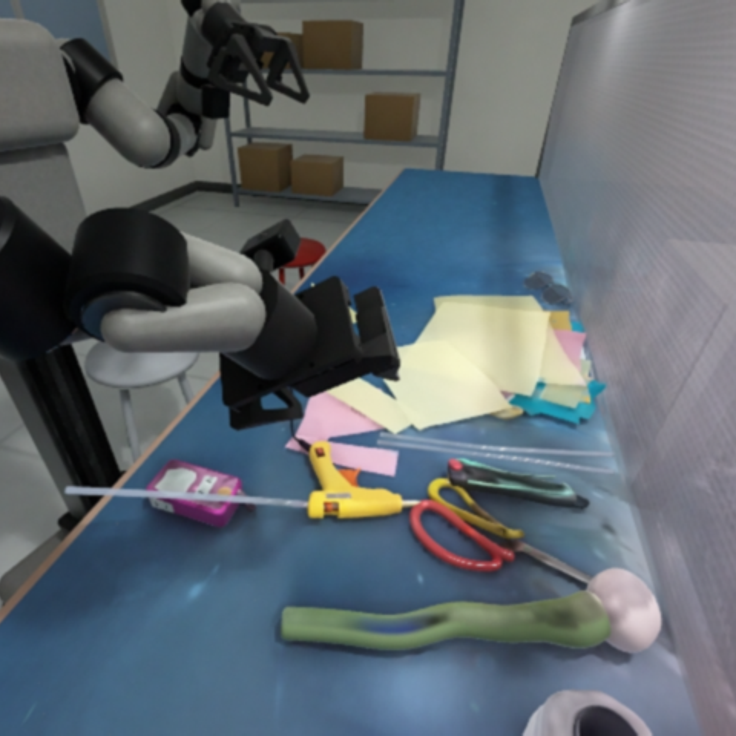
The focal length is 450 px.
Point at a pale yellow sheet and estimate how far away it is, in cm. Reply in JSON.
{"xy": [500, 356], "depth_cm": 77.4}
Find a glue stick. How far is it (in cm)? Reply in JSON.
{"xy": [169, 494], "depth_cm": 47.7}
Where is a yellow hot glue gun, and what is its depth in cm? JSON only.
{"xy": [319, 454], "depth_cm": 56.2}
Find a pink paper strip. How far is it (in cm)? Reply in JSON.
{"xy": [365, 462], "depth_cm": 58.6}
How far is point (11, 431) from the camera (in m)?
1.727
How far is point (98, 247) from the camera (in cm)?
21.3
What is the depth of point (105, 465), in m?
1.019
